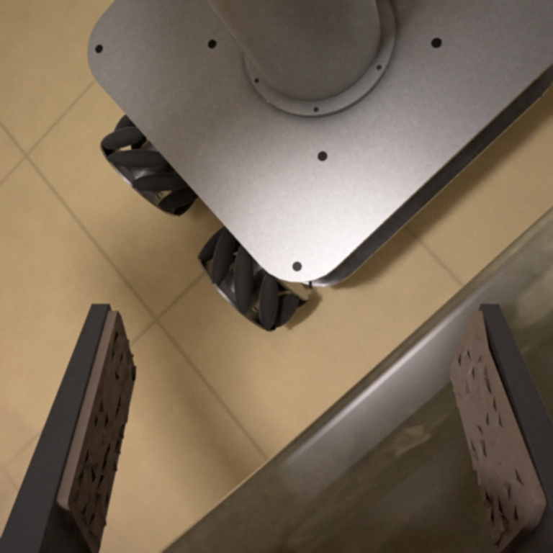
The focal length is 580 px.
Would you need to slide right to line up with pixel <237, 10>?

Nope

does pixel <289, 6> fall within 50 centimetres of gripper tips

Yep

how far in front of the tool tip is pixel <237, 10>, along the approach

43.0 centimetres more.

